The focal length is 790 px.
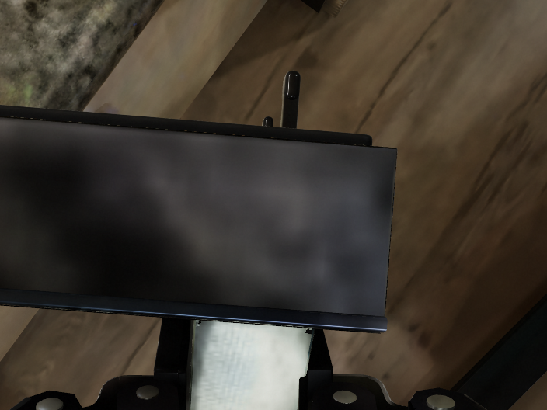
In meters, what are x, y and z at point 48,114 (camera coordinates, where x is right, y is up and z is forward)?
(-0.038, 0.015, 0.132)

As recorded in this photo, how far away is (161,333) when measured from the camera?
18.0cm

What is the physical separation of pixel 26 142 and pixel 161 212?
0.025 metres

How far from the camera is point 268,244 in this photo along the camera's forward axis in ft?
0.425

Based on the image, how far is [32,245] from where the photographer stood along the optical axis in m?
0.127

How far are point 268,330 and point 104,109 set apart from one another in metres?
0.516

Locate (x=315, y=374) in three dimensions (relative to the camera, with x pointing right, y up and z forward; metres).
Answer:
(0.009, -0.036, 0.168)

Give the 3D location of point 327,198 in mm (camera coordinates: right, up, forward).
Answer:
(9, 1, 130)

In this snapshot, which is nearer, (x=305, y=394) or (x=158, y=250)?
(x=158, y=250)

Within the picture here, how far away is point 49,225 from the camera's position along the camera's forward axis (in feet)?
0.417

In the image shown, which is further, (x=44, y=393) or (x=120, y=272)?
(x=44, y=393)

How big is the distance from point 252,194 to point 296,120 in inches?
3.12

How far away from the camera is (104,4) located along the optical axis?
413 mm

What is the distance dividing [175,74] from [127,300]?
753 millimetres

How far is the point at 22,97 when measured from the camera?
41.0 centimetres

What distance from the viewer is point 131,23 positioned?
1.385ft

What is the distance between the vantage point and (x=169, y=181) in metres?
0.128

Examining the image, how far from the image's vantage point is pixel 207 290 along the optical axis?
0.423 ft

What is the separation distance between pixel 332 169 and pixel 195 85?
96.2cm

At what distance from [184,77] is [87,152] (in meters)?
0.821

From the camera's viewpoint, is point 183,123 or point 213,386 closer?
point 183,123
